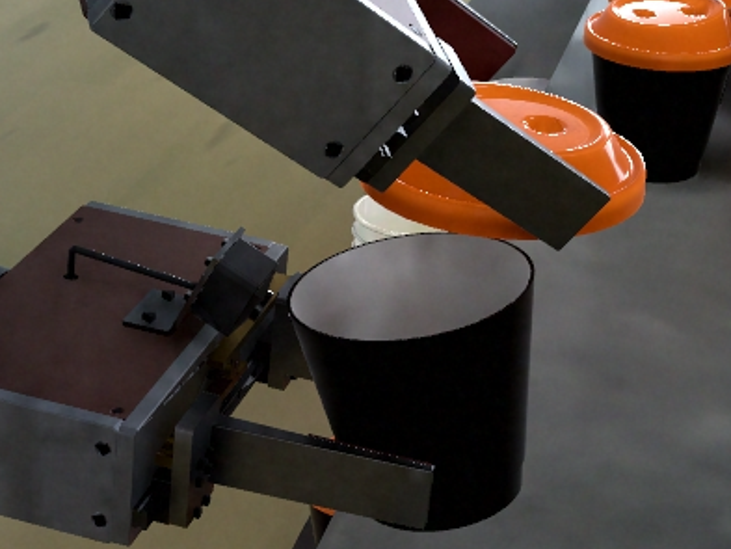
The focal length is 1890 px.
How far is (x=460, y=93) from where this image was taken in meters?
0.49

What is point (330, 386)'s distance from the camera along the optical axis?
2.003 feet

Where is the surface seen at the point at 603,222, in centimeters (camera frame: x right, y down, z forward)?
(7.1, -1.6, 56.5)

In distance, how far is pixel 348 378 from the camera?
0.60 meters

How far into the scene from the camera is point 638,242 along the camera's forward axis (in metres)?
1.01

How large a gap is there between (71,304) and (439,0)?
169 mm

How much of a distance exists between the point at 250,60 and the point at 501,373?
18.3 cm

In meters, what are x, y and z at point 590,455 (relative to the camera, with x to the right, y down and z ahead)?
(0.096, 0.077, 0.808)

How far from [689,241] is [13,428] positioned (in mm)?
506

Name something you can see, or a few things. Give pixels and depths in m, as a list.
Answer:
- black cup [425,374]: 0.592 m

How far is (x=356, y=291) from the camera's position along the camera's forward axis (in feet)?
2.16

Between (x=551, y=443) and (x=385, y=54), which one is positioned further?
(x=551, y=443)

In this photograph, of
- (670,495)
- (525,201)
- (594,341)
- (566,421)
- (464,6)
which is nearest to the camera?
(525,201)

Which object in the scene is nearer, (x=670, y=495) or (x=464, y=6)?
(x=464, y=6)

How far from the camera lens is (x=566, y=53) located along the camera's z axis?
4.215 feet

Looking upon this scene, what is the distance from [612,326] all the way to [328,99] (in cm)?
47.1

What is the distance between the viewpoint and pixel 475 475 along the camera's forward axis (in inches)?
24.32

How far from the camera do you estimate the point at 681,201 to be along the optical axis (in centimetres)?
105.9
